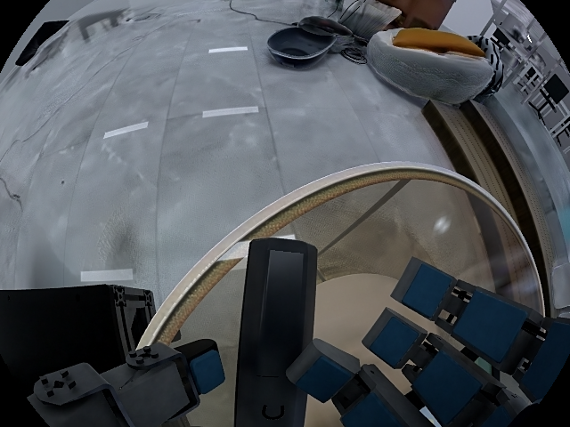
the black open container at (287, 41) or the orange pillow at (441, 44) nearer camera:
the orange pillow
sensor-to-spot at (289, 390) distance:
9.6 cm
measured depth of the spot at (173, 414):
6.0 cm
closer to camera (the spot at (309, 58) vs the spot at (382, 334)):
the spot at (382, 334)
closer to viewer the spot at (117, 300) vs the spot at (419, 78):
the spot at (117, 300)
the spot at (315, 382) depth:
8.1 cm
